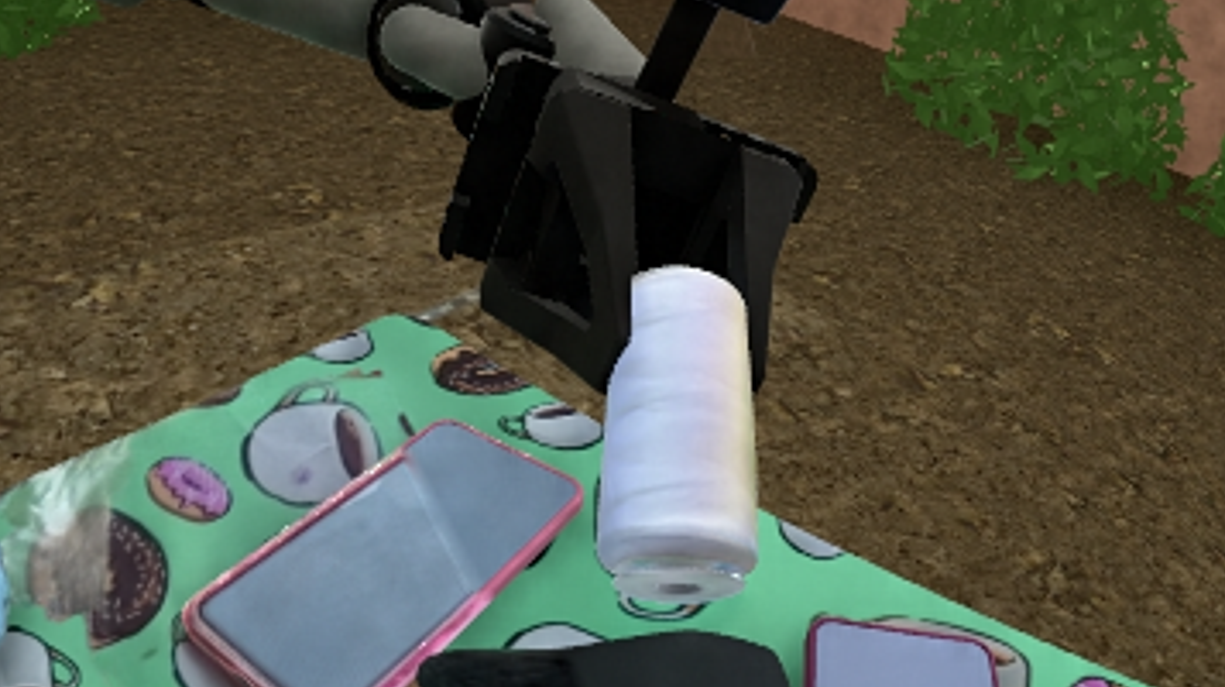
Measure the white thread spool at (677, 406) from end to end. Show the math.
True span ≈ 6.5 cm
Edge pixels: (677, 267), (677, 603)
Apparent span = 603 − 267 = 336 px
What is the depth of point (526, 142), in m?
0.238
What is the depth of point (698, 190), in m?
0.231
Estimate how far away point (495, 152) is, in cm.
23.8
